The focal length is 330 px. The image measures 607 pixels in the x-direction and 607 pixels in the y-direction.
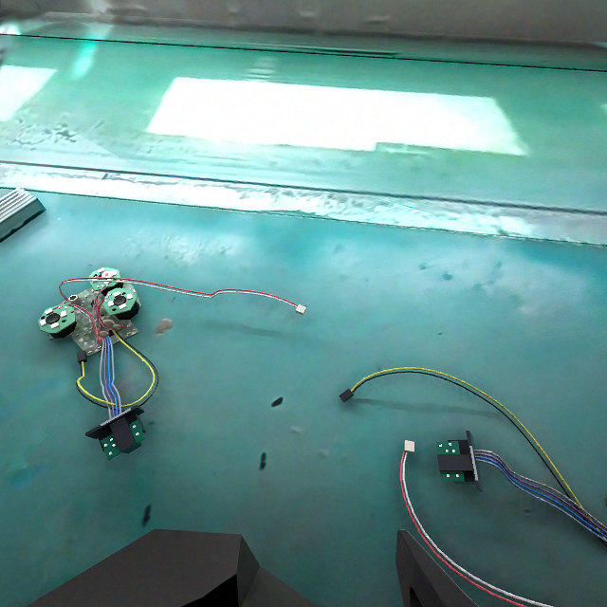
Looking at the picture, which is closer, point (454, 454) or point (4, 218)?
point (454, 454)

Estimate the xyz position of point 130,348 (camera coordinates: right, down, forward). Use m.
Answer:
(-0.104, 0.027, 0.202)

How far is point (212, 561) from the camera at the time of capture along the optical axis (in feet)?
0.05

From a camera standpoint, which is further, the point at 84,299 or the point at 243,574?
the point at 84,299

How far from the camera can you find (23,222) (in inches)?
10.34

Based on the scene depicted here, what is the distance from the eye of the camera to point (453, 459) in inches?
6.10

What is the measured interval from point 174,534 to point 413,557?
108 mm

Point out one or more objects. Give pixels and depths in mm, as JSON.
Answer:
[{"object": "aluminium heat sink bar", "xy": [11, 211], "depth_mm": 254}, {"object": "circuit board", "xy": [113, 308], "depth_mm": 207}]

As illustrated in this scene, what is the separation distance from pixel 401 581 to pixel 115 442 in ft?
0.43

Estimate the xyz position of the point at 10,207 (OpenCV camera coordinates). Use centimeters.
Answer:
(-22.5, -7.4, 25.7)

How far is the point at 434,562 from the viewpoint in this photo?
9.4 centimetres

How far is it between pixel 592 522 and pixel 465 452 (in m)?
0.06

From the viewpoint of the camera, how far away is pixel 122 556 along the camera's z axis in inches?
0.61

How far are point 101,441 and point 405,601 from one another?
0.456 ft

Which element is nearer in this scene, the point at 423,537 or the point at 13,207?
the point at 423,537

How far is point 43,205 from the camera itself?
0.889 feet

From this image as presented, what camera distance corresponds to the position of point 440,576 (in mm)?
88

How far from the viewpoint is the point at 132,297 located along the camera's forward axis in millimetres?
211
